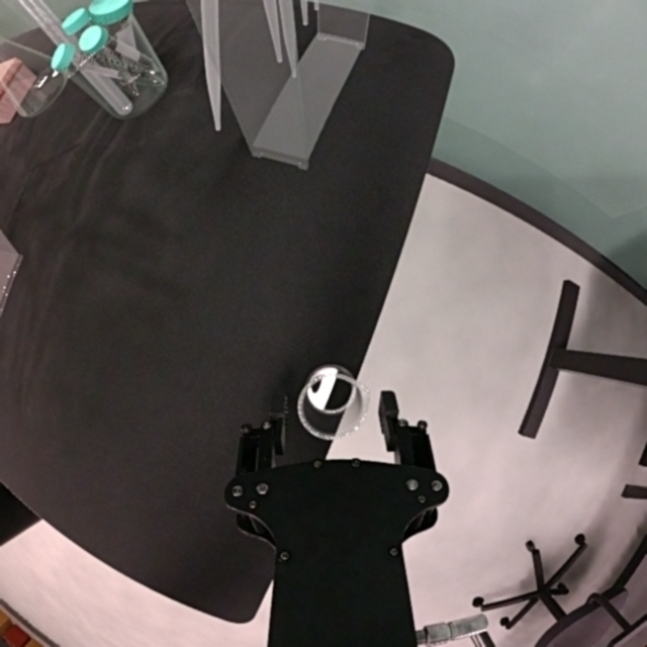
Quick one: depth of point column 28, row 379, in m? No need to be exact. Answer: 0.22 m
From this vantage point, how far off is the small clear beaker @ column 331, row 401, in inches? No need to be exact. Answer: 9 in
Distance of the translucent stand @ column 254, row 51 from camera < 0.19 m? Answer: yes
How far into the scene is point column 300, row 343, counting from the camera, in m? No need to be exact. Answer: 0.22 m
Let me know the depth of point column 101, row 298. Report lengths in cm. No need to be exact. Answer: 22 cm
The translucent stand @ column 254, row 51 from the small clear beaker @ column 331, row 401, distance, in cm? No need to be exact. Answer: 21 cm
